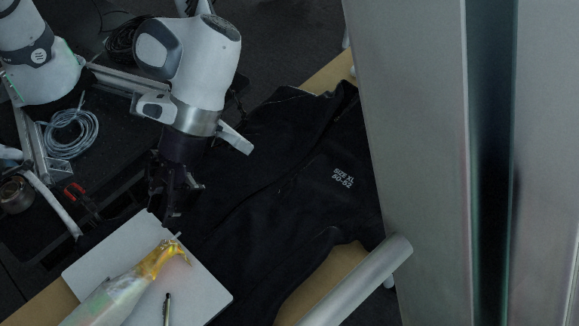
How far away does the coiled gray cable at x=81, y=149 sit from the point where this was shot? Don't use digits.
five feet

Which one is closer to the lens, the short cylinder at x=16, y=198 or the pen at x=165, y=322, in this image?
the pen

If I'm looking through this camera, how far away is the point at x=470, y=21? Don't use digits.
two feet

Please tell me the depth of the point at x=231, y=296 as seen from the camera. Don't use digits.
four feet

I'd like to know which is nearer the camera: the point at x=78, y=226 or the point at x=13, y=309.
the point at x=78, y=226

